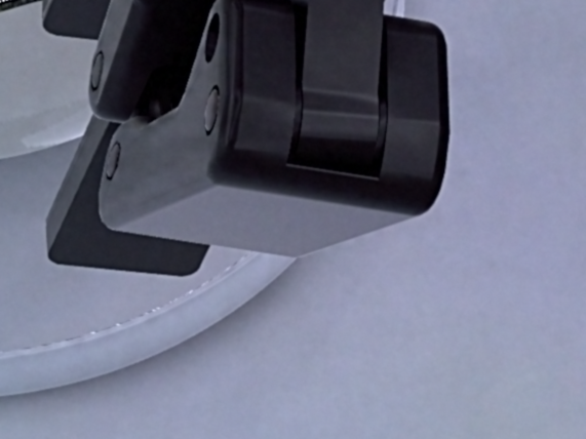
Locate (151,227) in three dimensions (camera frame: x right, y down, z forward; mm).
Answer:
(-18, 1, 480)

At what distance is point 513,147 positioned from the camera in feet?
2.41

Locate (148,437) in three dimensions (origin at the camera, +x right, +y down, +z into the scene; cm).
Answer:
(-2.6, 3.9, 70.3)

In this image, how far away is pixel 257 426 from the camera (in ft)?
2.31

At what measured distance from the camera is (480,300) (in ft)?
2.36

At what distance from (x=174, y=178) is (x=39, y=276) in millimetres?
250

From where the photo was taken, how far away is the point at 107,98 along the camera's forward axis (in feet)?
1.63

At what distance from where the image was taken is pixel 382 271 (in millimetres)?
721

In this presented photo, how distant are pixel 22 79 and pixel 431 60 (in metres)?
0.21

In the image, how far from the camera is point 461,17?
74.9 centimetres

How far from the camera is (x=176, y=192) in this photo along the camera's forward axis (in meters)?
0.46

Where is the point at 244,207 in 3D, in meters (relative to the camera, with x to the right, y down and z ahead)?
(-0.006, -0.001, 0.456)

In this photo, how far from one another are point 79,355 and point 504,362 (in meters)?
0.08

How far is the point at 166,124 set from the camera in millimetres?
463

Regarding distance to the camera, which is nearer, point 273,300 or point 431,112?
point 431,112

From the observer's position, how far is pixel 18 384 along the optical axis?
27.62 inches

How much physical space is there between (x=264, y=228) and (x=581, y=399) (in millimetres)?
247
